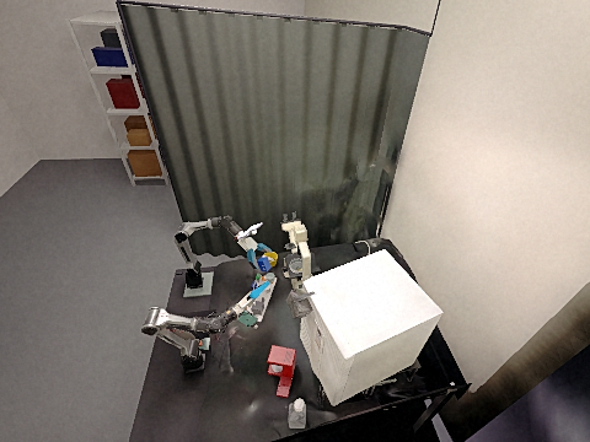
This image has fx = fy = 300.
check: width of the large white box at pixel (341, 337) < 0.8 m? Yes or no? Yes.
Find the depth of the coffee maker. Approximately 1.45 m.
